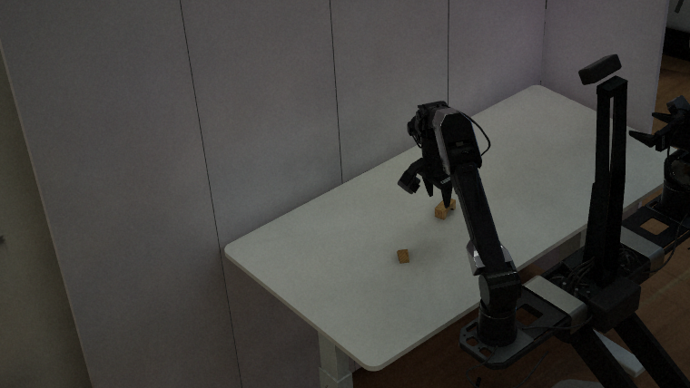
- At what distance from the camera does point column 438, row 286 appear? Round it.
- 2.6 m
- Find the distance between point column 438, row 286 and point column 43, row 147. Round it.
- 1.0 m
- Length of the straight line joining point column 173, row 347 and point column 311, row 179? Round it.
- 0.6 m
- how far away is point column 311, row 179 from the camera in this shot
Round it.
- 2.9 m
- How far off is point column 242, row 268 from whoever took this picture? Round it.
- 2.7 m
